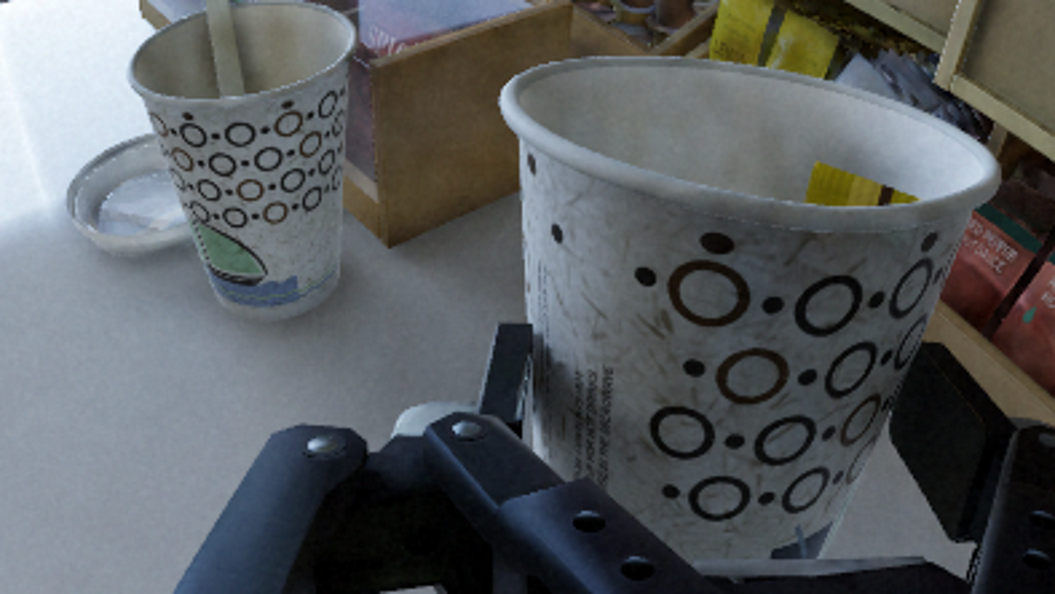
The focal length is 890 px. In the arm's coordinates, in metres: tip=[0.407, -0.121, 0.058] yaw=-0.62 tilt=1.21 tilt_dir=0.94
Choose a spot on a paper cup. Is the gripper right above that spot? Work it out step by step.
Paper cup: pixel (274, 231)
Going straight down, the gripper lands at: (705, 396)
Offset right in the picture ≈ -0.138 m
Offset up in the picture ≈ 0.138 m
Picture right, in the arm's axes = (cos(yaw), sin(yaw)) = (cos(-0.62), sin(-0.62)) = (0.814, -0.581)
Picture up, in the arm's axes = (-sin(yaw), cos(yaw)) = (0.581, 0.814)
Move = offset right × picture right + offset up × picture up = -0.138 × (0.814, -0.581) + 0.138 × (0.581, 0.814) = (-0.032, 0.193) m
Target = tip + move = (0.407, -0.121) + (-0.032, 0.193) = (0.375, 0.072) m
Length of the move = √((-0.032)² + 0.193²) = 0.196 m
Lined up (within 0.02 m)? 0.196 ≥ 0.02, so no
